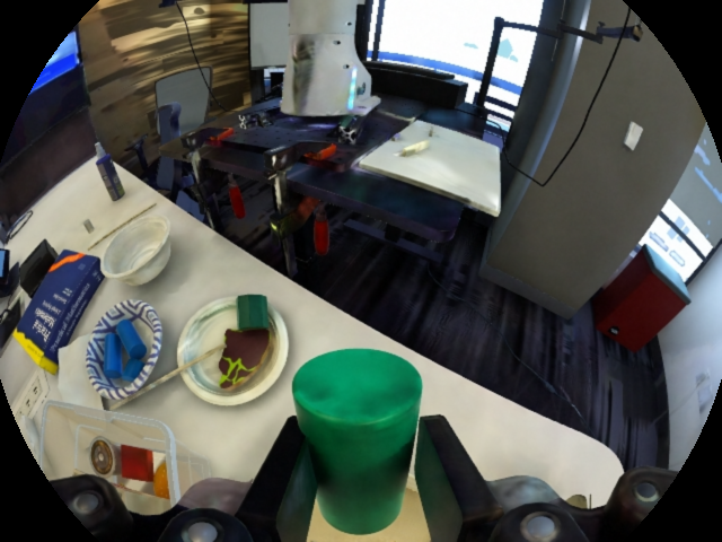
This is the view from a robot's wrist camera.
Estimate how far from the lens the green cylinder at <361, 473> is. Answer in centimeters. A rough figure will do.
4 centimeters from the camera.

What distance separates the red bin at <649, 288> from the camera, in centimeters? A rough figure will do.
It's roughly 85 centimeters from the lens.

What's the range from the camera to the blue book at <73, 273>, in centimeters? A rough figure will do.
It's 28 centimeters away.

